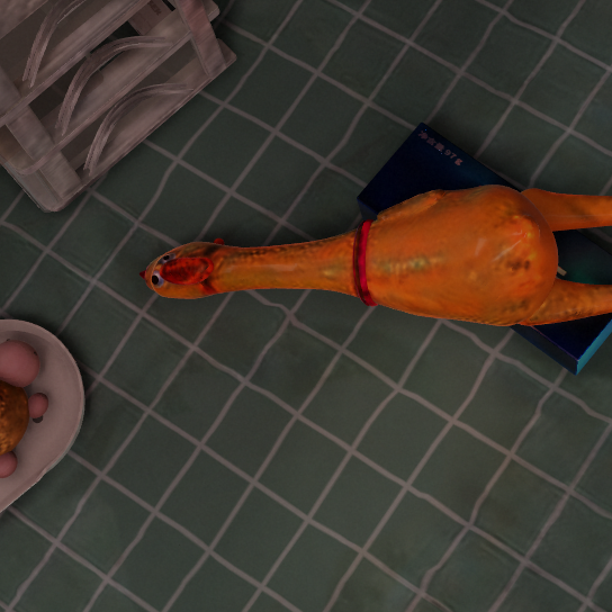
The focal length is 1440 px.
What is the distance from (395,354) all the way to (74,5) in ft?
0.90

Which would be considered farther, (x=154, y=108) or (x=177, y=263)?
(x=154, y=108)

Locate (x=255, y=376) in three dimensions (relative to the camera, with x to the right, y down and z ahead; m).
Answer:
(-0.030, 0.042, 0.863)

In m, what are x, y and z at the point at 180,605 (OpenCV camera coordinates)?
(-0.072, 0.173, 0.828)

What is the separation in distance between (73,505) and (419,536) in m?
0.20

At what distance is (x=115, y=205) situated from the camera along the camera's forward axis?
91.0cm

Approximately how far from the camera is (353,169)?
2.938ft

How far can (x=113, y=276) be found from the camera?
894 millimetres

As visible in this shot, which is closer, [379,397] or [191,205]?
[379,397]

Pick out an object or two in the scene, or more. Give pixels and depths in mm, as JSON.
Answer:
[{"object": "orange rubber chicken", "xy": [415, 266], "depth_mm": 784}]

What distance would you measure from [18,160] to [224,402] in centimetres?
18.8

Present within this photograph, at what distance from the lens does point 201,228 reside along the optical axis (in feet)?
2.94

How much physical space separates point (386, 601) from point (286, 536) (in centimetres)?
6.9

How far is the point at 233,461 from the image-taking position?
84.9cm

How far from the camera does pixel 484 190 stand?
2.590 ft

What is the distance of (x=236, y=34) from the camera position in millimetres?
935

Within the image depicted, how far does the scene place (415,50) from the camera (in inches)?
35.90
